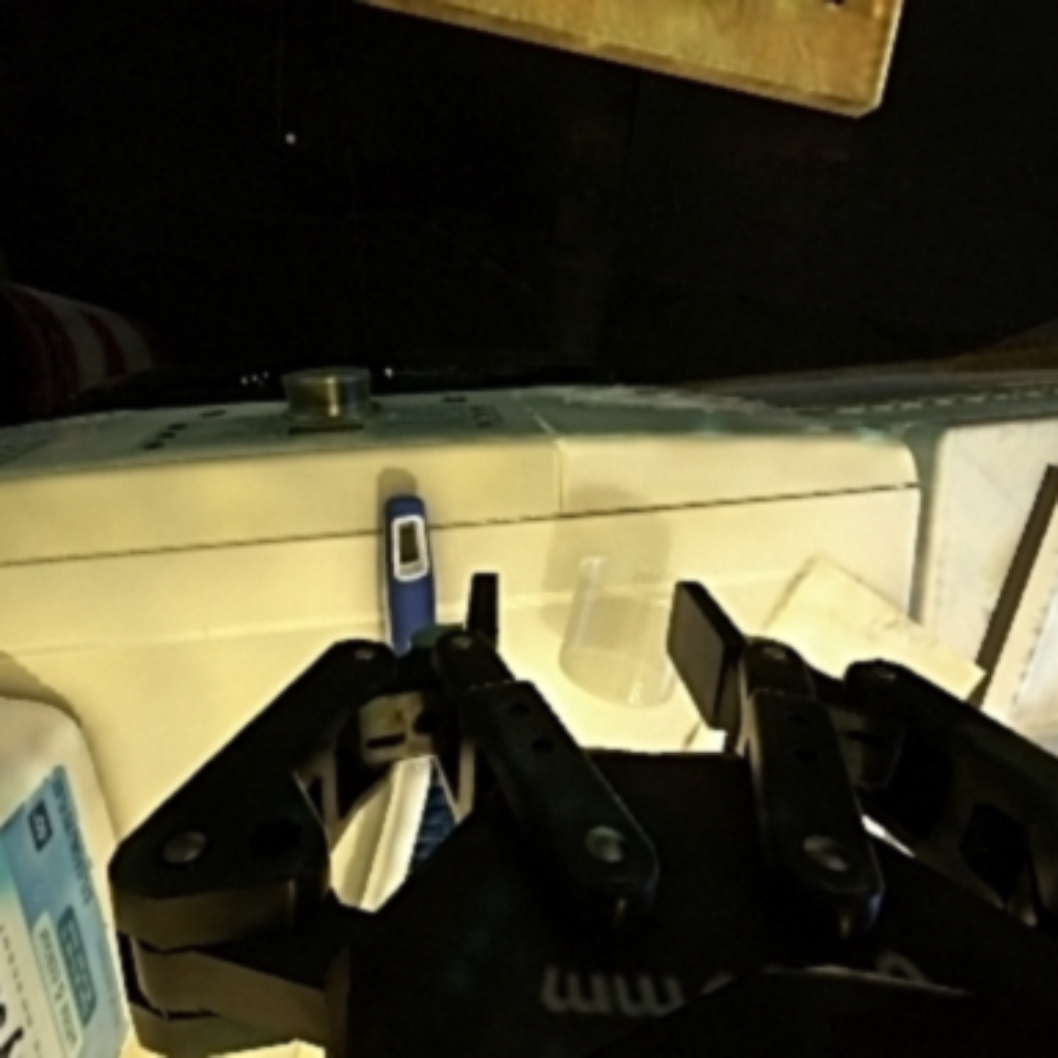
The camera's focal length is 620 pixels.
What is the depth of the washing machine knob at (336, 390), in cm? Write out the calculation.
True size ≈ 4.7 cm
Edge pixels: (286, 396), (369, 387)
Size in the image = √((369 - 286)² + (396 - 387)²) = 83 px
Distance = focal length × true size / size in the image = 620 × 4.7 / 83 = 35.1 cm
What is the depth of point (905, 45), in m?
1.29
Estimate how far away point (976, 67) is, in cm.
131.9
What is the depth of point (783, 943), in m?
0.07
